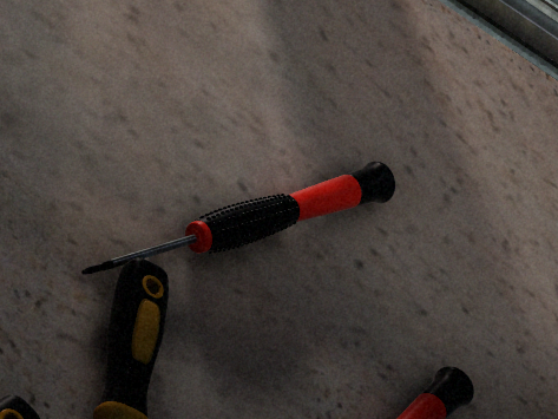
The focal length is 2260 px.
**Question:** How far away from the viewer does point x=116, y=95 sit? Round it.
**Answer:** 77 cm

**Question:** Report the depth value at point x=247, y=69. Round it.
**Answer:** 81 cm

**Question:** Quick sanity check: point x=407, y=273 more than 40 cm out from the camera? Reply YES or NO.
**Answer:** YES

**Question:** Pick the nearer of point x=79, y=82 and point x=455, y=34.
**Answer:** Point x=79, y=82

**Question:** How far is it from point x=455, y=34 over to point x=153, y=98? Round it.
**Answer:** 17 cm

